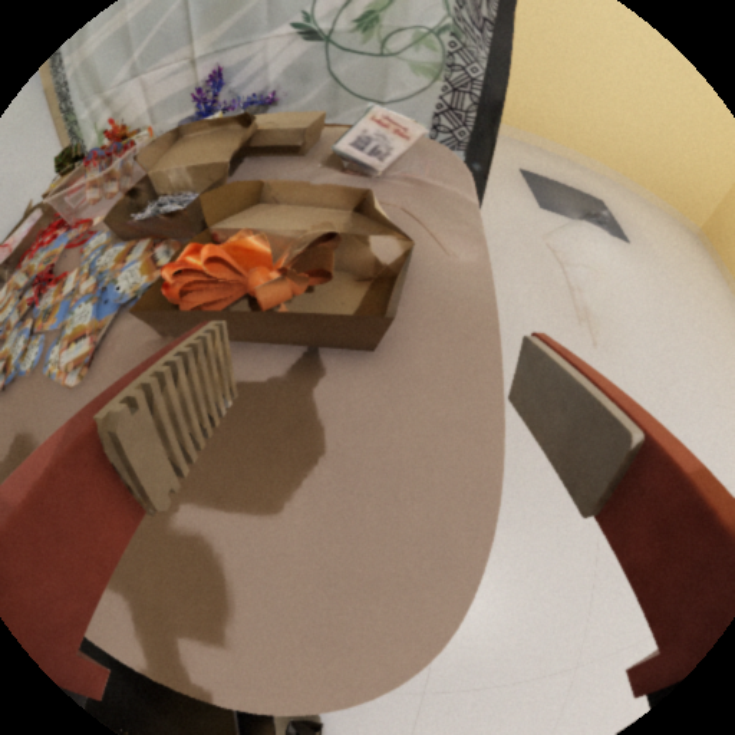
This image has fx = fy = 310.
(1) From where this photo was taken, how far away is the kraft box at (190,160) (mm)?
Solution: 301
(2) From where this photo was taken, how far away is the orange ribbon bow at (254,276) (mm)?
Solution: 227
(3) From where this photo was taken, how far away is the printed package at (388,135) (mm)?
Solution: 343
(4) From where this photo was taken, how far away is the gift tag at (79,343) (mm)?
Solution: 215
